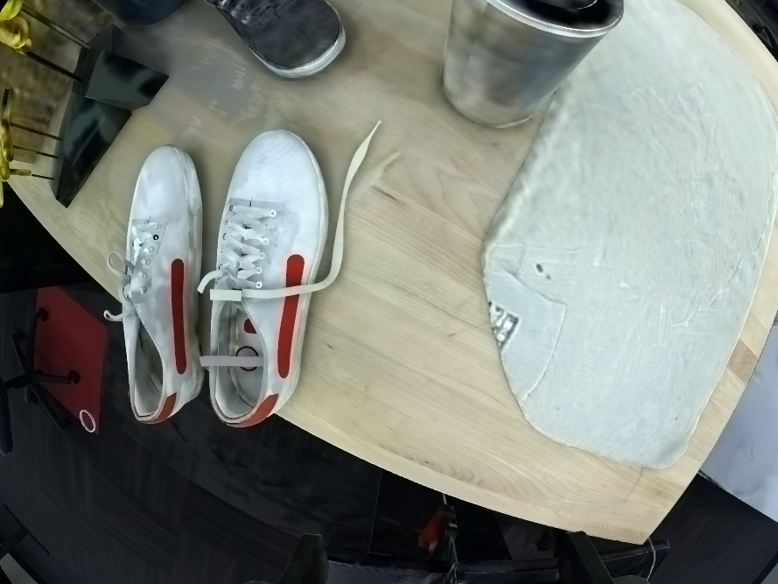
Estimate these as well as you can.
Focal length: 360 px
To be level with the white red sneaker at pixel [156, 292], the gripper must still advance 10.3 centimeters.
For alignment with the white red sneaker at pixel [156, 292], the direction of travel is left.
I can touch the pale cloth at pixel [620, 148] with my fingertips by moving 17.9 centimeters to the right, 23.3 centimeters up and 19.5 centimeters forward.
